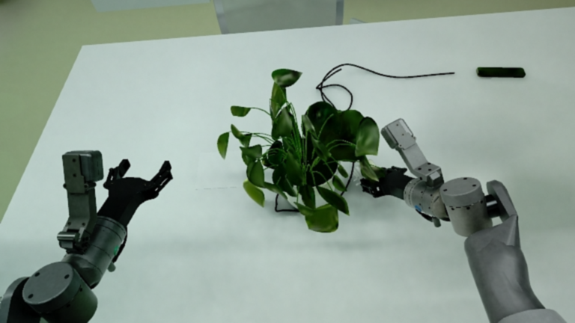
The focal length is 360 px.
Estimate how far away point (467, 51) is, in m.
1.09
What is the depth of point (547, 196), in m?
0.80
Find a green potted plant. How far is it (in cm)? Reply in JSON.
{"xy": [312, 185], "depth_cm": 72.2}
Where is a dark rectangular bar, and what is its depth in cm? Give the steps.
Location: (507, 71)
Edge pixels: (476, 72), (524, 72)
Size in pixels = 524 - 476 = 48 px
Real size ~ 13.2 cm
Depth = focal length * real size / size in pixels = 360 * 13.2 / 48 = 99.0 cm
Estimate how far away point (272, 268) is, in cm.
75.8
